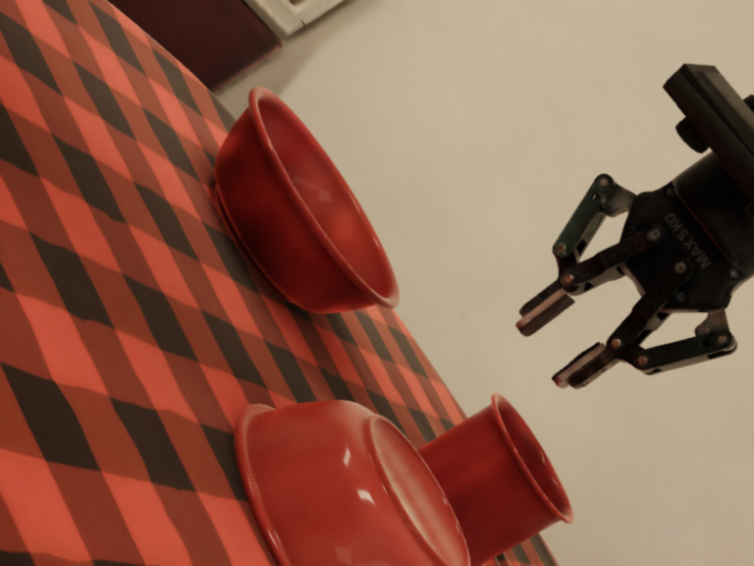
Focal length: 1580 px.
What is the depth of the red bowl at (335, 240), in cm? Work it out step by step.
Real size ≈ 13.5 cm
Edges: (234, 123), (354, 310)
Apparent size = √((354 - 234)² + (310 - 123)²) = 222 px
Depth = focal length × real size / apparent size = 1580 × 13.5 / 222 = 96.1 cm
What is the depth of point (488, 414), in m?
0.96
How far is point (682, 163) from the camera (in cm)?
149.2
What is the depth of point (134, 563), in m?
0.58
